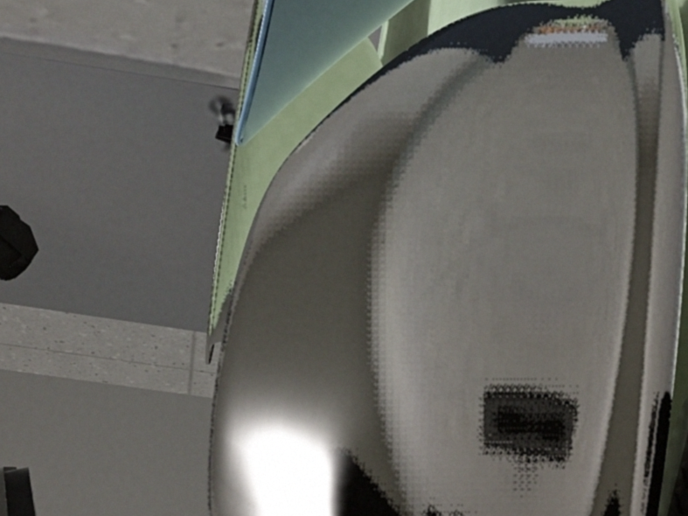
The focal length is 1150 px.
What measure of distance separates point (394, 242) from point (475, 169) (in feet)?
0.036

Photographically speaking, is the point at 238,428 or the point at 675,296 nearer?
the point at 675,296

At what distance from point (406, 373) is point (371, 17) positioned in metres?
0.179

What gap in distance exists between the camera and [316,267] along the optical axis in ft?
0.408

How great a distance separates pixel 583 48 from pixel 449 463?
4.9 centimetres

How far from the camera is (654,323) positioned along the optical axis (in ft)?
0.337

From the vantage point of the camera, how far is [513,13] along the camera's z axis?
13.9 centimetres

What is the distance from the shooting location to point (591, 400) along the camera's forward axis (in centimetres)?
10.5

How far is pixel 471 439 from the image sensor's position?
10.8cm

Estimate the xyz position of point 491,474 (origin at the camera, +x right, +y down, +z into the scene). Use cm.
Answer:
(1.4, 2.0, 10.7)

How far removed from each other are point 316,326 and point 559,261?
1.06 inches

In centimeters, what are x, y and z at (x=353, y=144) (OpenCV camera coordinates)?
(0.1, -1.3, 13.2)

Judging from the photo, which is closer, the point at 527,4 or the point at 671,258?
the point at 671,258

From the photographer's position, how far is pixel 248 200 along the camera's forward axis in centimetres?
50.2

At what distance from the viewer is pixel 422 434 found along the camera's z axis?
110mm

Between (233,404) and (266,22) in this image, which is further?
(266,22)

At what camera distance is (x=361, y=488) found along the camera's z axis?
0.113 m

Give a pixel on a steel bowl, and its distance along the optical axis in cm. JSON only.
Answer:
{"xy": [452, 353], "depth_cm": 11.0}
